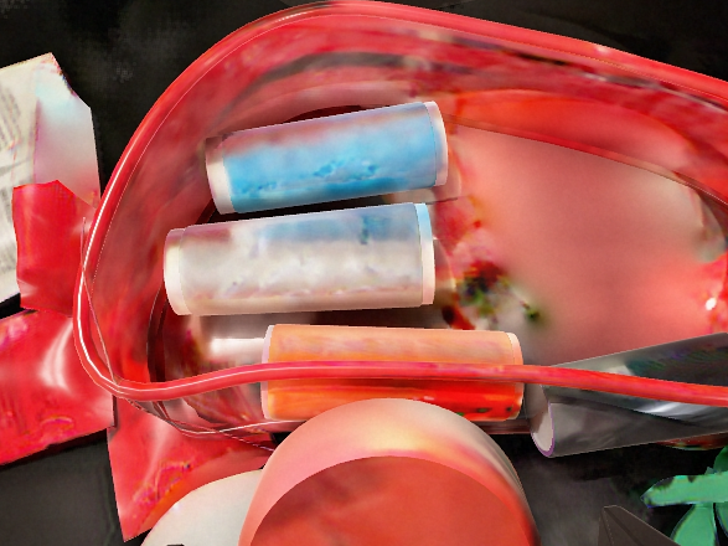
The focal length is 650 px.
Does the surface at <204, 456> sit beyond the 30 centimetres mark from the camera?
No.
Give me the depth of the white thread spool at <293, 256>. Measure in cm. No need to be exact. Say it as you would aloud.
Thirteen centimetres.
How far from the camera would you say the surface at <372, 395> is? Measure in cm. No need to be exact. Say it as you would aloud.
Twelve centimetres.
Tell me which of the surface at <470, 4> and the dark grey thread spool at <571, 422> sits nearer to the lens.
The dark grey thread spool at <571, 422>.
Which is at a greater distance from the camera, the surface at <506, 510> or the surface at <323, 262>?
The surface at <323, 262>.
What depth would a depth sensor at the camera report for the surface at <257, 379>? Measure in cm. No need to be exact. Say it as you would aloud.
Twelve centimetres.
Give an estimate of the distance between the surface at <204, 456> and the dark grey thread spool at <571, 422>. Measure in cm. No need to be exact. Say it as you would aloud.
Eight centimetres.
